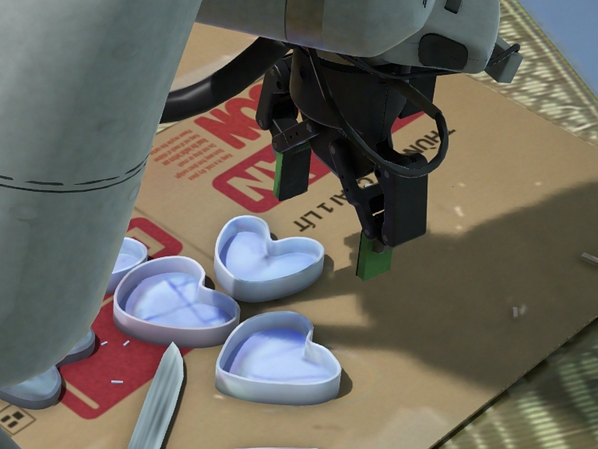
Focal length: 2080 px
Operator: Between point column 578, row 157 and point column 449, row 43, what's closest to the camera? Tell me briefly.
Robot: Looks like point column 449, row 43.
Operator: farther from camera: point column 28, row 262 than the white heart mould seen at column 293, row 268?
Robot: no
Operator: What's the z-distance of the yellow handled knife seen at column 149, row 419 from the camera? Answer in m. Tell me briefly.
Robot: The camera is 1.37 m from the yellow handled knife seen at column 149, row 419.
